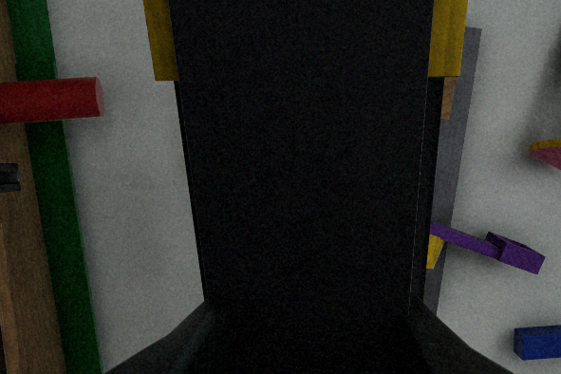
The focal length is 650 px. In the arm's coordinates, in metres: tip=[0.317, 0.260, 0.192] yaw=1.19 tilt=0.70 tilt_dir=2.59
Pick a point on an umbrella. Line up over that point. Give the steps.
Umbrella: at (555, 153)
Spot straight below the gripper: (270, 166)
Error right in the picture ≈ 0.135 m
Error up in the picture ≈ 0.004 m
Picture right, in the arm's axes = (cos(yaw), sin(yaw)) = (cos(1.19), sin(1.19)) = (0.372, 0.928)
Picture up, in the arm's axes = (-sin(yaw), cos(yaw)) = (-0.928, 0.372)
Move = error right * picture right + error up * picture up = 0.135 * (0.372, 0.928) + 0.004 * (-0.928, 0.372) = (0.047, 0.127) m
Goal = tip + move = (0.317, 0.260) + (0.047, 0.127) = (0.364, 0.387) m
Length of the move = sqrt(0.047^2 + 0.127^2) = 0.135 m
Lined up before the move (within 0.02 m)? 0.135 >= 0.02, so no
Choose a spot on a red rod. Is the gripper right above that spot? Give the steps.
Red rod: at (39, 105)
Spot straight below the gripper: (270, 166)
Error right in the picture ≈ -0.094 m
Error up in the picture ≈ 0.029 m
Picture right, in the arm's axes = (cos(yaw), sin(yaw)) = (cos(1.19), sin(1.19)) = (0.372, 0.928)
Picture up, in the arm's axes = (-sin(yaw), cos(yaw)) = (-0.928, 0.372)
Move = error right * picture right + error up * picture up = -0.094 * (0.372, 0.928) + 0.029 * (-0.928, 0.372) = (-0.062, -0.076) m
Goal = tip + move = (0.317, 0.260) + (-0.062, -0.076) = (0.255, 0.184) m
Length of the move = sqrt((-0.062)^2 + (-0.076)^2) = 0.098 m
Lined up (within 0.02 m)? 0.098 >= 0.02, so no
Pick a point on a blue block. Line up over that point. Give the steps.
Blue block: at (539, 336)
Spot straight below the gripper: (270, 166)
Error right in the picture ≈ 0.143 m
Error up in the picture ≈ -0.097 m
Picture right, in the arm's axes = (cos(yaw), sin(yaw)) = (cos(1.19), sin(1.19)) = (0.372, 0.928)
Picture up, in the arm's axes = (-sin(yaw), cos(yaw)) = (-0.928, 0.372)
Move = error right * picture right + error up * picture up = 0.143 * (0.372, 0.928) + (-0.097) * (-0.928, 0.372) = (0.143, 0.097) m
Goal = tip + move = (0.317, 0.260) + (0.143, 0.097) = (0.460, 0.357) m
Length of the move = sqrt(0.143^2 + 0.097^2) = 0.173 m
Lined up before the move (within 0.02 m)? 0.173 >= 0.02, so no
